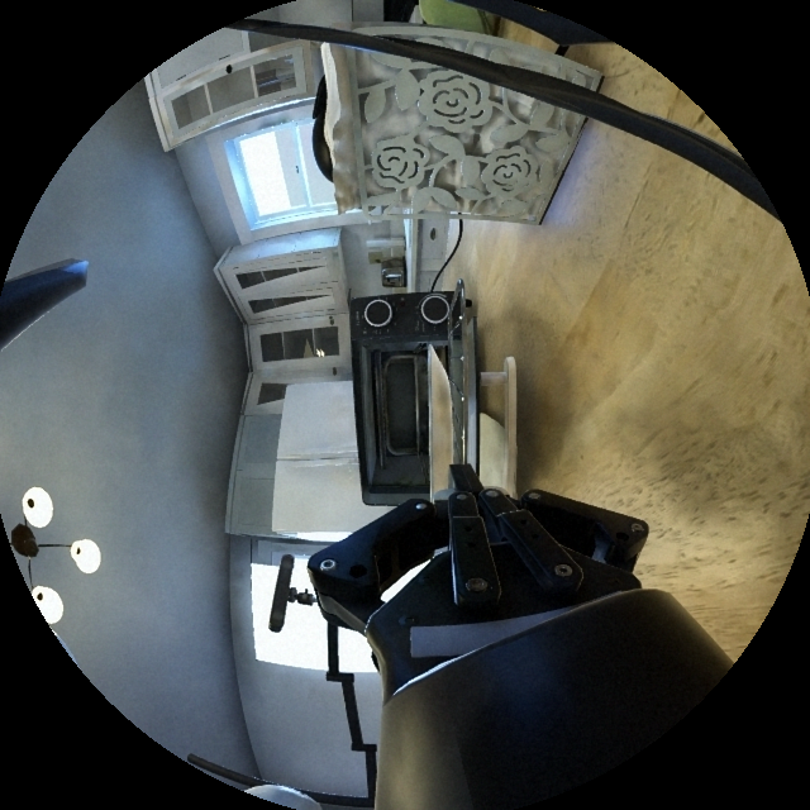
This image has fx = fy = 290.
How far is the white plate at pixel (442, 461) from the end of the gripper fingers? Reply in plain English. That's about 1.7 in.
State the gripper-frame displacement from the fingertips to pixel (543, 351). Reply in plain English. 3.8 in right, 3.0 in up and 3.7 in forward.
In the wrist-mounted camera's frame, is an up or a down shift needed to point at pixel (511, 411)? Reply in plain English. Up, in the camera frame.
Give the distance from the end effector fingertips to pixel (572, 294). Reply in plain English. It measures 6.4 in.
